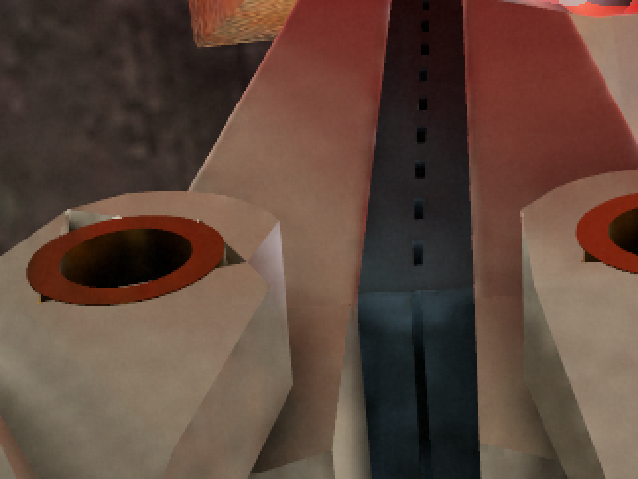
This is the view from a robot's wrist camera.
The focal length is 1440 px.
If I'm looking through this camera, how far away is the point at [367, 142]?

Roughly 6.6 centimetres from the viewpoint.

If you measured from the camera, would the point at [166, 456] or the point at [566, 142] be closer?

That's the point at [166, 456].

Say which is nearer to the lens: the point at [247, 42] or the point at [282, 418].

The closer one is the point at [282, 418].

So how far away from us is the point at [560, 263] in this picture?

Looks like 4.2 centimetres.

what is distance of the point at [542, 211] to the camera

I'd estimate 4.5 centimetres.

